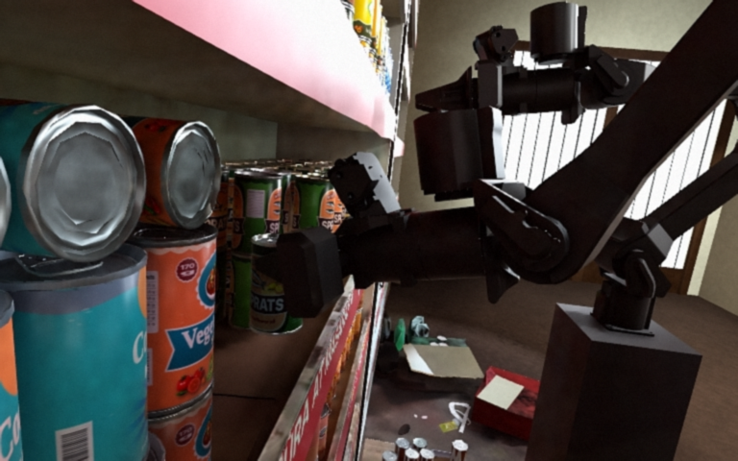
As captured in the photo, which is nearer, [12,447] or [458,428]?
[12,447]

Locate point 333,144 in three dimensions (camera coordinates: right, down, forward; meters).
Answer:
(-0.093, -0.228, 1.083)

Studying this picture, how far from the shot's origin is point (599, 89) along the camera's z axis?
526 mm

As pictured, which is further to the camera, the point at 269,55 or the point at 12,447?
the point at 269,55

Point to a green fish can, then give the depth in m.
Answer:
(254, 194), 0.438 m

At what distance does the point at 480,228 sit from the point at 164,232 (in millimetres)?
211

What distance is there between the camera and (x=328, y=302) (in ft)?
0.950

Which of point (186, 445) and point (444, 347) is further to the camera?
point (444, 347)

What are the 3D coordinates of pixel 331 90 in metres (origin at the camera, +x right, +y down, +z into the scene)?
(-0.024, -0.089, 0.259)

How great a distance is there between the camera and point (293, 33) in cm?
17.4

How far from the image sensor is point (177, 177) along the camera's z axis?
0.192 meters

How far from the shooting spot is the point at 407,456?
144.8 centimetres

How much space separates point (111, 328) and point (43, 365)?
0.065 ft

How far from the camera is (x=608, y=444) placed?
1.874ft

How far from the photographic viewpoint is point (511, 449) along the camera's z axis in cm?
166.5

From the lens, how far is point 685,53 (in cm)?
21.9

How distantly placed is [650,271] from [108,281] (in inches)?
24.43

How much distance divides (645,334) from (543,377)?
7.36 inches
